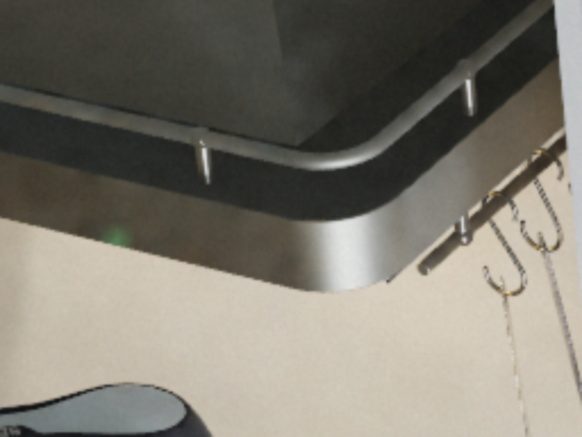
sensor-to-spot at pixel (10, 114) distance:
2.7m
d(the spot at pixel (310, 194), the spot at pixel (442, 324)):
0.6m
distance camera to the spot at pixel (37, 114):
2.7m
